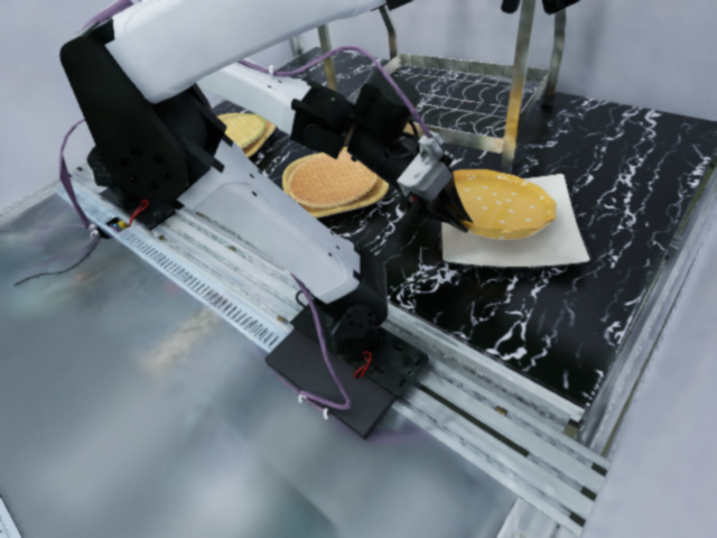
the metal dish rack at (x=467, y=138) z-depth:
79.6 centimeters
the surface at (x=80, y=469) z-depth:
54.5 centimeters
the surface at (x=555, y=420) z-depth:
53.0 centimeters
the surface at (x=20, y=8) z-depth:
88.1 centimeters
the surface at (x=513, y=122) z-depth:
73.4 centimeters
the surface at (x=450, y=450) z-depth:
49.8 centimeters
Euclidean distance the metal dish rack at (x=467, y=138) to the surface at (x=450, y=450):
55.1 centimeters
